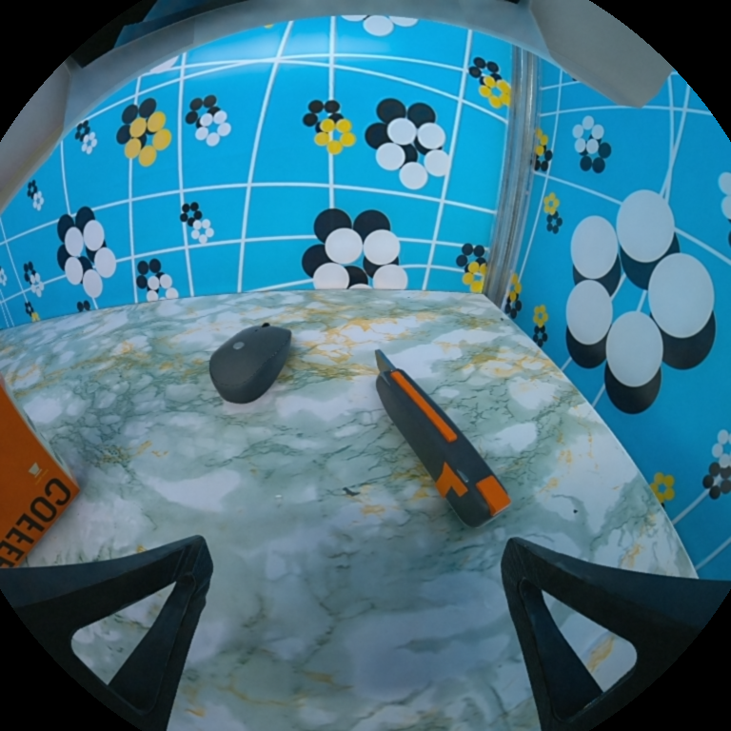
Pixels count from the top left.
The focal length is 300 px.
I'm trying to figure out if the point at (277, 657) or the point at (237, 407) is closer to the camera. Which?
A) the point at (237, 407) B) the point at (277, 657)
B
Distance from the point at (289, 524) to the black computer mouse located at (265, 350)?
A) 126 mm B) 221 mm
A
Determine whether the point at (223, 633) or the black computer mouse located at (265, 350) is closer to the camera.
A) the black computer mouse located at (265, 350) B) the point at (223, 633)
B
